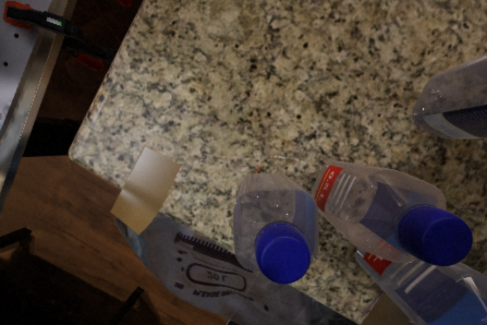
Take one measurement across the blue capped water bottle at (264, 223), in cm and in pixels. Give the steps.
Physical size ≈ 5.9 cm
Edge pixels: (233, 223), (319, 223)
Apparent size = 319 − 233 = 86 px
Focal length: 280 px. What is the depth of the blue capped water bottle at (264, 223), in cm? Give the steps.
Depth = focal length × physical size / apparent size = 280 × 5.9 / 86 = 19.2 cm
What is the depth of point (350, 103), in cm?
30.9
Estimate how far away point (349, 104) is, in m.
0.309
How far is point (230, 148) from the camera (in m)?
0.320
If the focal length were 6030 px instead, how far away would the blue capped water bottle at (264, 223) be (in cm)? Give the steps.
Depth = focal length × physical size / apparent size = 6030 × 5.9 / 86 = 413.7 cm
